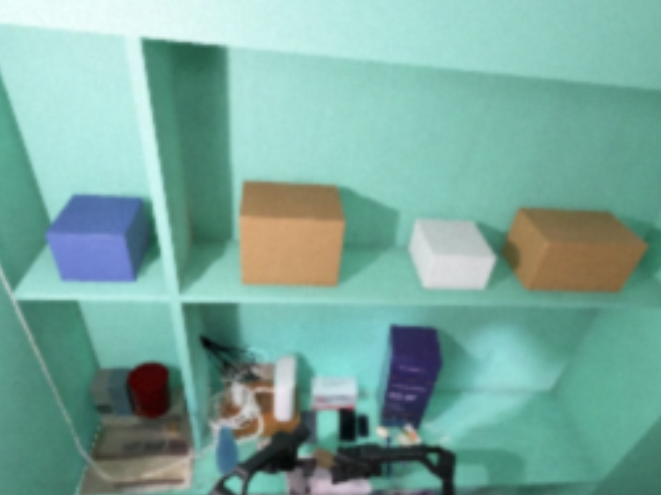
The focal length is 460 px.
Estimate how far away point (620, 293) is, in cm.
151.4
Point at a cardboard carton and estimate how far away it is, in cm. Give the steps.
Location: (312, 214)
Edges: (239, 234), (342, 234)
Apparent size = 342 - 239 = 103 px
Actual size ≈ 27.6 cm
Distance from the camera = focal length * actual size / apparent size = 460 * 27.6 / 103 = 123.3 cm
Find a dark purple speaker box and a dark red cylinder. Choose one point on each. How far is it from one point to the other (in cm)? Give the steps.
Dark purple speaker box: pixel (420, 354), depth ≈ 170.5 cm
Dark red cylinder: pixel (140, 385), depth ≈ 167.4 cm
Offset across the image ≈ 103.5 cm
Depth offset = 170.5 - 167.4 = 3.1 cm
Straight-line distance = sqrt(offset across the image^2 + depth offset^2) = sqrt(103.5^2 + 3.1^2) = 103.5 cm
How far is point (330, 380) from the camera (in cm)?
197.7
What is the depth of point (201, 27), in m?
0.856
